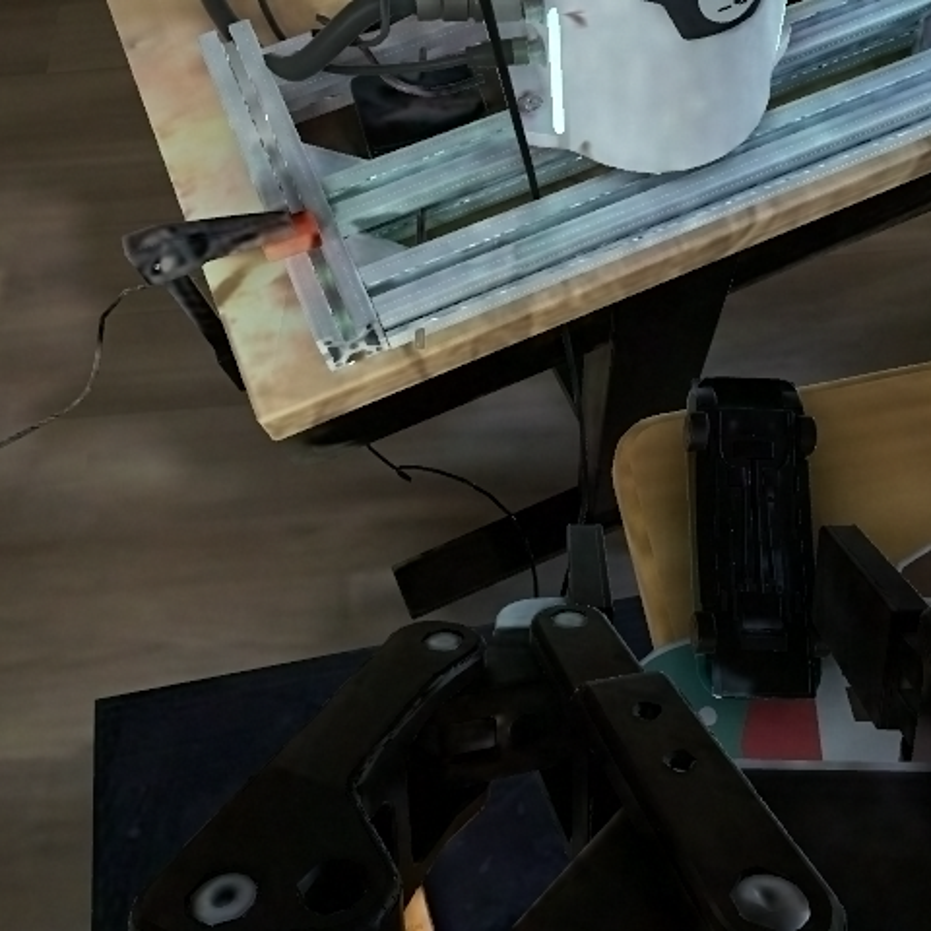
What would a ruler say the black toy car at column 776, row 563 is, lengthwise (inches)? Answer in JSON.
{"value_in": 2.7}
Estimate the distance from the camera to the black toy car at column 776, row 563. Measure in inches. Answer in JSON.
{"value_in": 6.8}
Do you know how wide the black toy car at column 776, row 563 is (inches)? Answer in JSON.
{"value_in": 1.0}
